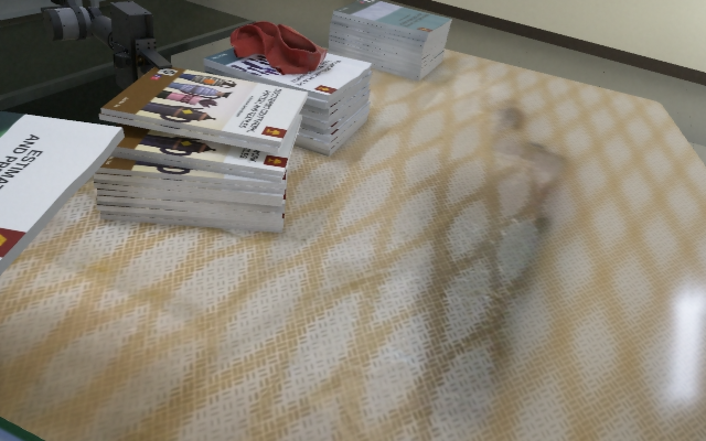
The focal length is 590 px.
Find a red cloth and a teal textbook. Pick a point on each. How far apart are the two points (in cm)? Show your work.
Red cloth: pixel (301, 58), depth ≈ 115.3 cm
Teal textbook: pixel (368, 15), depth ≈ 158.1 cm
Offset across the image ≈ 27.4 cm
Depth offset = 158.1 − 115.3 = 42.8 cm
Straight-line distance = √(offset across the image² + depth offset²) = √(27.4² + 42.8²) = 50.8 cm
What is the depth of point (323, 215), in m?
0.97
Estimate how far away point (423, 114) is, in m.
1.39
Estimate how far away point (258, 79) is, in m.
1.12
